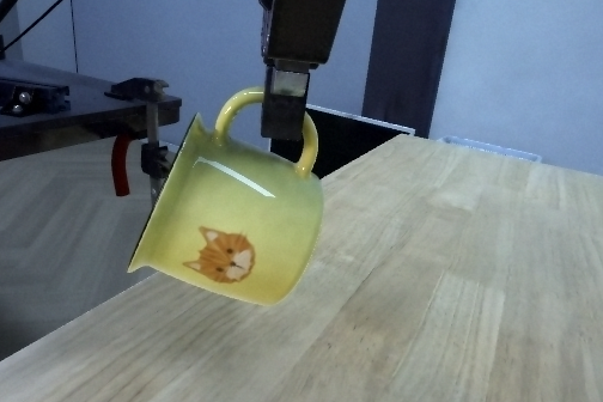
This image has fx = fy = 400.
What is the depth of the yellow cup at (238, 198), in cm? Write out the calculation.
Real span ≈ 8.4 cm
Edge pixels: (170, 168), (320, 234)
Span in pixels = sqrt((320 - 170)^2 + (234 - 168)^2) = 164 px
Depth = focal length * real span / span in pixels = 400 * 8.4 / 164 = 20.5 cm
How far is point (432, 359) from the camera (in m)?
0.26
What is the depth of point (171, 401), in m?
0.21
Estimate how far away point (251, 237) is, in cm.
19.8
